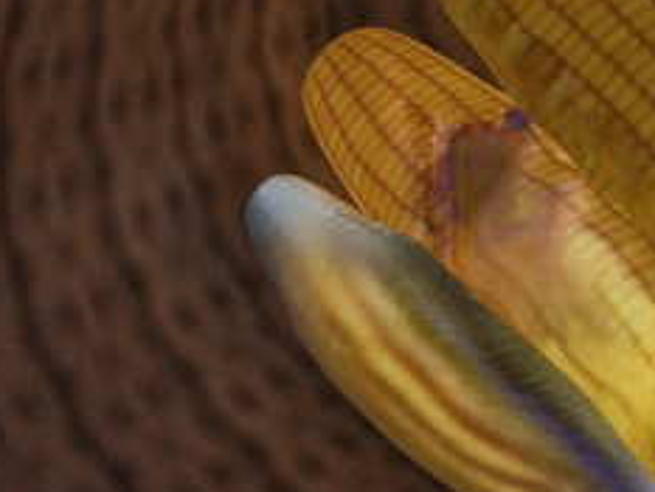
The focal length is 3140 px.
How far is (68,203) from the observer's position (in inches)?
30.68

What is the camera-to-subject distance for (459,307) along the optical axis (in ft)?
2.554

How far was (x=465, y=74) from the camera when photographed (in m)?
0.828

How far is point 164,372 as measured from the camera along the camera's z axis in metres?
0.777

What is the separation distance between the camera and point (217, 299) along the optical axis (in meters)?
0.803

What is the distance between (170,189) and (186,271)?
0.075 ft

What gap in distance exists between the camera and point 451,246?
805 mm

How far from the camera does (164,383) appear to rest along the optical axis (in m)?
0.775

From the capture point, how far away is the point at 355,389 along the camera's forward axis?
2.576 ft

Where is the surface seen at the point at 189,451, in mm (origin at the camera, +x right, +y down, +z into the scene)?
(-33, 50, 763)

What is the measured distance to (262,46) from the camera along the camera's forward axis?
0.850 metres

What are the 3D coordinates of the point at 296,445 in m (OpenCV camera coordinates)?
(-0.008, 0.049, 0.780)

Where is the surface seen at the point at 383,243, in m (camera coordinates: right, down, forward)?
(0.014, -0.001, 0.787)
